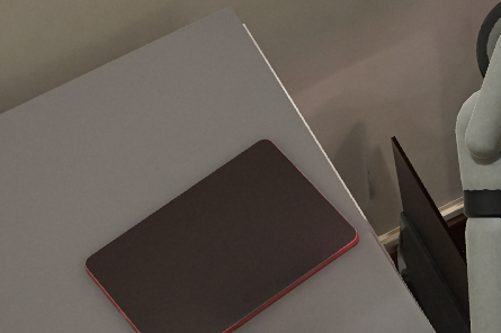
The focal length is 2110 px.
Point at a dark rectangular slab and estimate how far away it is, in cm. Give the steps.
Position in the image: (255, 248)
Edge pixels: (125, 319), (315, 186)
Apparent size = √((315 − 125)² + (319 − 186)²) = 232 px
Actual size ≈ 25.1 cm
Distance from the camera = focal length × actual size / apparent size = 2110 × 25.1 / 232 = 228.3 cm
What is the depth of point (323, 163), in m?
2.299
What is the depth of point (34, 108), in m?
2.416
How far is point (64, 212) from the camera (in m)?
2.327
